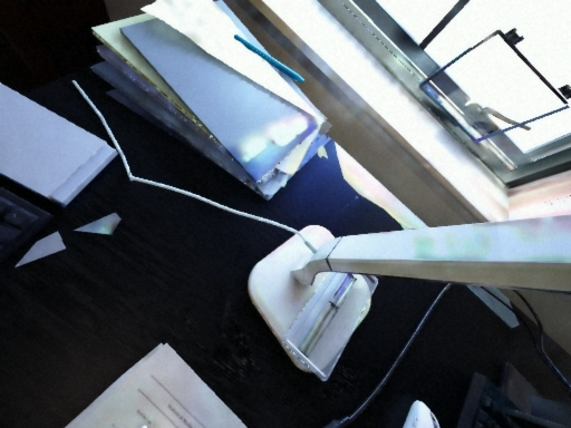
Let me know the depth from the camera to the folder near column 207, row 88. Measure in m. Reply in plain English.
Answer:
Roughly 0.342 m from the viewpoint.
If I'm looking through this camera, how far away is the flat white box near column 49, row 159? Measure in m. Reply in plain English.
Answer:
I'd say 0.262 m.
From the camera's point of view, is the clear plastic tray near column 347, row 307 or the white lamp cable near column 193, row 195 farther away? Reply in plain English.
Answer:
The clear plastic tray is more distant.
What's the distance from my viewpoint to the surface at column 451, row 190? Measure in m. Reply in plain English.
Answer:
0.504 m from the camera.
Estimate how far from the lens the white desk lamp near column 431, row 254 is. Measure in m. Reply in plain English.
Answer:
0.154 m, roughly.
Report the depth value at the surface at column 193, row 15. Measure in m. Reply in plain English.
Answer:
Somewhere near 0.360 m.
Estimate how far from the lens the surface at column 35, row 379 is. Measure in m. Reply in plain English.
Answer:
The camera is 0.219 m from the surface at column 35, row 379.
